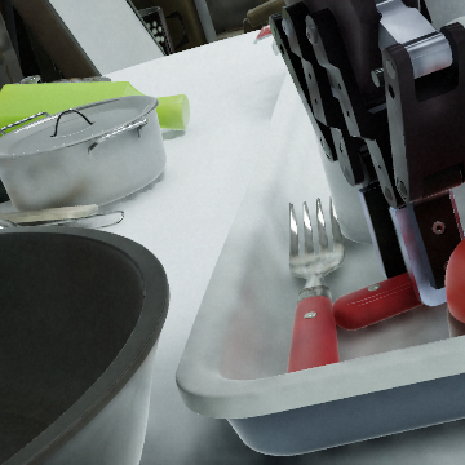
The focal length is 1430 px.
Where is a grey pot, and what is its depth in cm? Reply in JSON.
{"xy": [124, 173], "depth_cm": 76.6}
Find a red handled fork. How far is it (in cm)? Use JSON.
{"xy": [306, 341], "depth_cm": 47.5}
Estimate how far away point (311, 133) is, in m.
0.762
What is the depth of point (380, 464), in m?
0.417
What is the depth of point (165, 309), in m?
0.412
